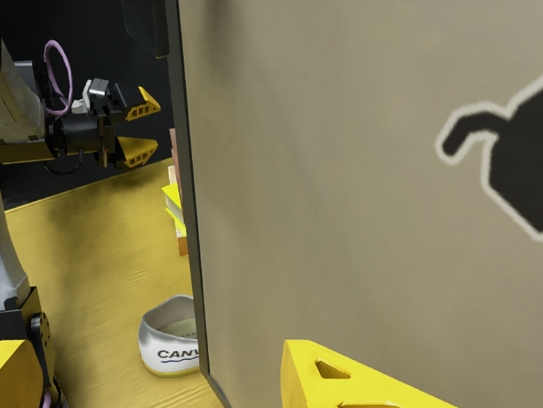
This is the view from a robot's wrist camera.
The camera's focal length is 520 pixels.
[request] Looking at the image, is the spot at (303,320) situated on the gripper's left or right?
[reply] Right
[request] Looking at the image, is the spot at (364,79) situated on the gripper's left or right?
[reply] Right
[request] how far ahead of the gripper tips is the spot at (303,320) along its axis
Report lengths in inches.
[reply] Roughly 4.1 in
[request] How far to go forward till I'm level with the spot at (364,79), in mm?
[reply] Roughly 85 mm
